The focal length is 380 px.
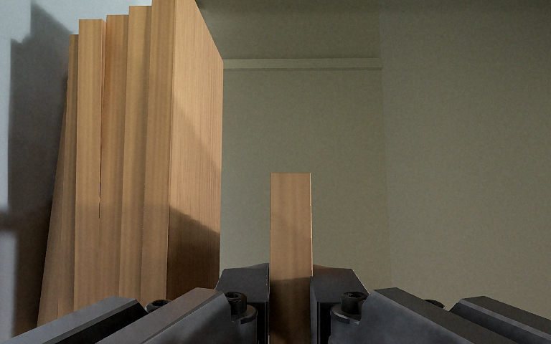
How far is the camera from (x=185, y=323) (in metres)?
0.05

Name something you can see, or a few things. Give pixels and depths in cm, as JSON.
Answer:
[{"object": "tan board", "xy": [298, 195], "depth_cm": 10.5}]

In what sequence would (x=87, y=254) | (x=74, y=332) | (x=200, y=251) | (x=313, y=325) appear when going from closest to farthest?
(x=74, y=332) < (x=313, y=325) < (x=87, y=254) < (x=200, y=251)

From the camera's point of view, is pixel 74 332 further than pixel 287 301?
No

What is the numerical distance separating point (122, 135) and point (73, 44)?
57 mm

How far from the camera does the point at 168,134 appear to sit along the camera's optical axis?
17.2cm

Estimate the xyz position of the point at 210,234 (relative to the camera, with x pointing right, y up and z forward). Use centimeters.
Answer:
(-4.3, -4.2, 25.7)

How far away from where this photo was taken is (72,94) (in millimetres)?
190

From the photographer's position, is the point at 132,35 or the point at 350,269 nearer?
the point at 350,269

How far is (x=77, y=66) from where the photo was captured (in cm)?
19.1

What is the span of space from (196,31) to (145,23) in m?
0.04

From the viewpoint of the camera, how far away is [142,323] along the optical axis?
0.05 meters

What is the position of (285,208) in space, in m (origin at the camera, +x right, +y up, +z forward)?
(0.003, -0.010, 0.104)

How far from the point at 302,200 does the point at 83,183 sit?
0.12 m

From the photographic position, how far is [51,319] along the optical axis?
0.722ft

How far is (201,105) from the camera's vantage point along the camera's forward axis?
9.09 inches

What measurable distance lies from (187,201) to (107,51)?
8.2 cm

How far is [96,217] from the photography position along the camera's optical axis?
0.18m
